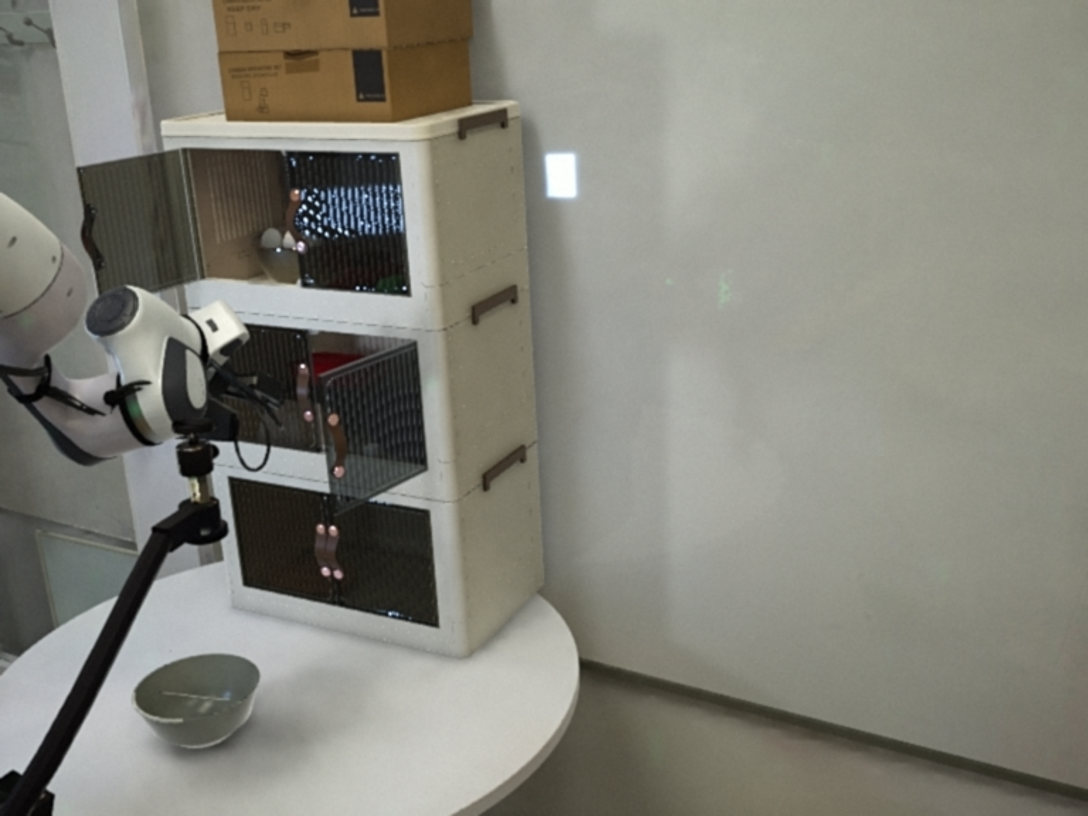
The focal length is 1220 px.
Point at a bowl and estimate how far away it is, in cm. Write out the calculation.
Pixel: (179, 700)
Edge pixels: (148, 725), (258, 670)
Apparent span = √((258 - 148)² + (725 - 670)²) = 123 px
True span ≈ 16.8 cm
Depth = focal length × true span / apparent span = 1220 × 16.8 / 123 = 166.6 cm
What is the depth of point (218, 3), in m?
1.775
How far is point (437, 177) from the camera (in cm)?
168.0
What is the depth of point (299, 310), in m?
1.836
